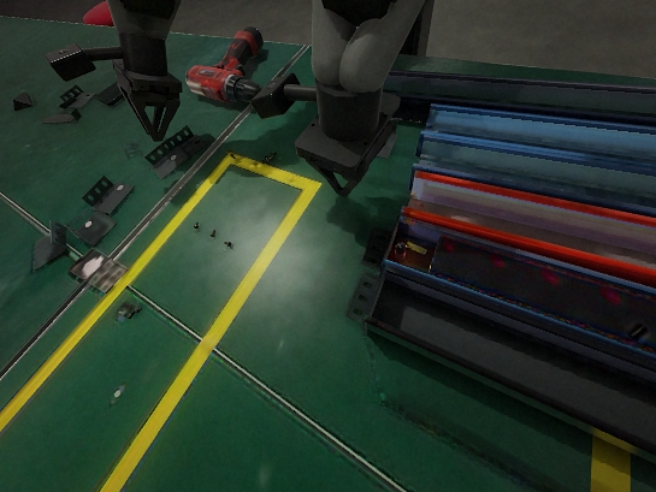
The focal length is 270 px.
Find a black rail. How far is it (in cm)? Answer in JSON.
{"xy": [454, 322], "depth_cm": 27.2}
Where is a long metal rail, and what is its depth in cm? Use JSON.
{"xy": [464, 89], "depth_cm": 40.3}
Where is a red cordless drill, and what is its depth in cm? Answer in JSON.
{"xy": [206, 79], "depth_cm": 51.6}
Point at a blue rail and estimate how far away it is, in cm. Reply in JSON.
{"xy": [572, 185], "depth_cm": 31.7}
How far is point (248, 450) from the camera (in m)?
0.255
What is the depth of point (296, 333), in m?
0.301
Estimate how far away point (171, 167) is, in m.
0.472
